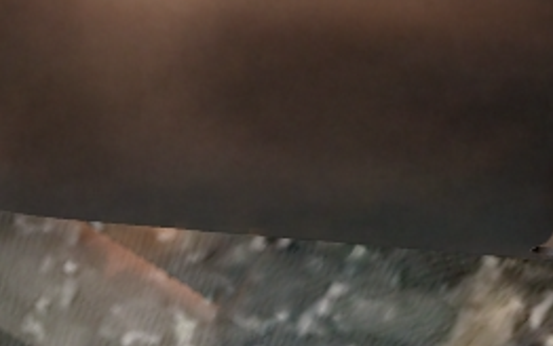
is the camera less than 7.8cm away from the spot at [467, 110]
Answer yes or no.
no
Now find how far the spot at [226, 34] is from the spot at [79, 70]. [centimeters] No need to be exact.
~2cm
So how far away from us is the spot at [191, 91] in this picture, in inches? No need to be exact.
~5in
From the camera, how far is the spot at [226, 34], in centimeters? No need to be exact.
~12cm
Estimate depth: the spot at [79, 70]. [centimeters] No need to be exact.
~13cm
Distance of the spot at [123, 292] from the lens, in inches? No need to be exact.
~7in
